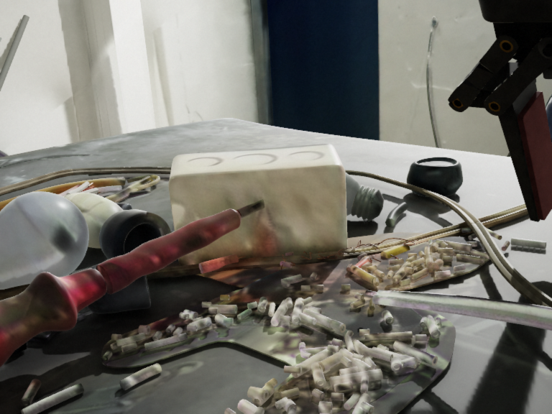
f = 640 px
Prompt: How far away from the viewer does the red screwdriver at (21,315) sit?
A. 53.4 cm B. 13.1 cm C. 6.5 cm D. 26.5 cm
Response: D

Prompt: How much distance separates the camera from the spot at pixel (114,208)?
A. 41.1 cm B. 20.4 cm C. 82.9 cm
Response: A

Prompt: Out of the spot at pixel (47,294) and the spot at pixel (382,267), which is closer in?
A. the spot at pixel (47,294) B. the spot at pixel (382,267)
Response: A

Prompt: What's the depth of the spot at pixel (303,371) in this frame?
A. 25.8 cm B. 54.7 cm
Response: A

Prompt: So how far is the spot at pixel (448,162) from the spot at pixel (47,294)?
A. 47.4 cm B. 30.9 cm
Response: B

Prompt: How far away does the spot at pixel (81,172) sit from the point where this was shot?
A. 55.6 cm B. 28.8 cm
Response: A

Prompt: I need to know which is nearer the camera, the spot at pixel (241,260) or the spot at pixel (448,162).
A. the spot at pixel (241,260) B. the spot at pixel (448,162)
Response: A

